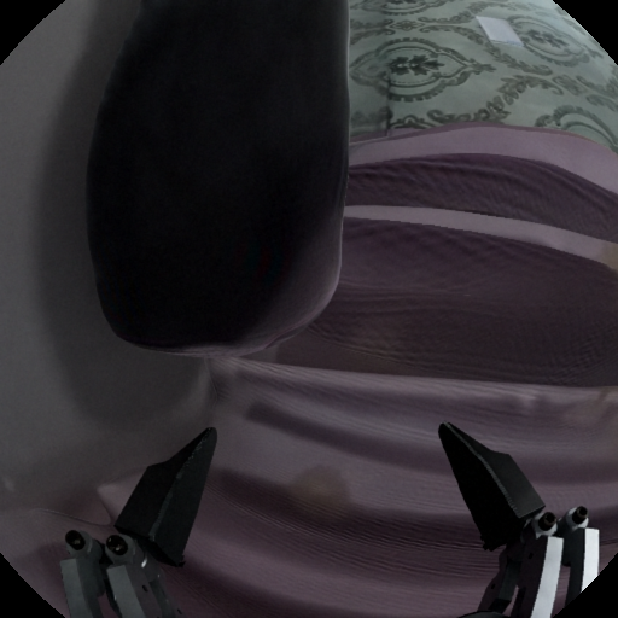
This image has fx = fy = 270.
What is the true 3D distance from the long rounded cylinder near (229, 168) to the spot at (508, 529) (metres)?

0.158 m

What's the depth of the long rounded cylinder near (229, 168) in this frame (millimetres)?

95 mm

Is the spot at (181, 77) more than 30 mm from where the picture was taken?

yes

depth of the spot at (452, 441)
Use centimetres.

9.0 cm

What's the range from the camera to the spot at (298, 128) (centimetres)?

10.4 cm

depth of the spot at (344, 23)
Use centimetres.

11.0 cm

